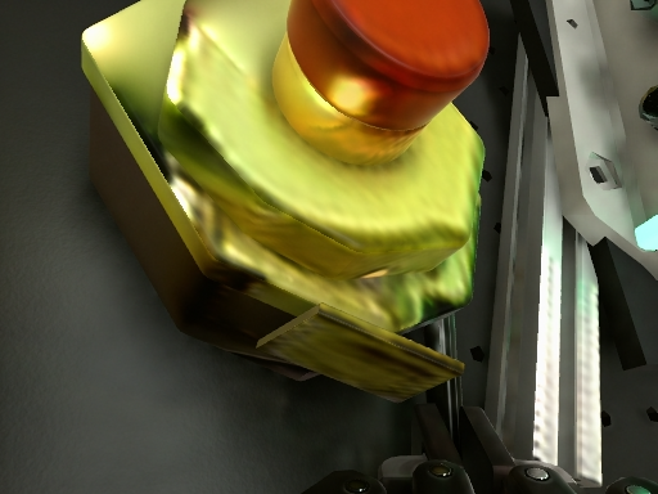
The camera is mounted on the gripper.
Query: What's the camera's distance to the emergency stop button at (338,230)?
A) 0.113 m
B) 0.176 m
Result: A
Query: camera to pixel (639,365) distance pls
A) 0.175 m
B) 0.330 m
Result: A
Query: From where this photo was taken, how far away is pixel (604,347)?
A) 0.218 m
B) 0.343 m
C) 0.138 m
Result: A
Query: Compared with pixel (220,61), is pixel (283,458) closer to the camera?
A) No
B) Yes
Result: A
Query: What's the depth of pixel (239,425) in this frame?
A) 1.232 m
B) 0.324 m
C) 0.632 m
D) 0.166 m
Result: D
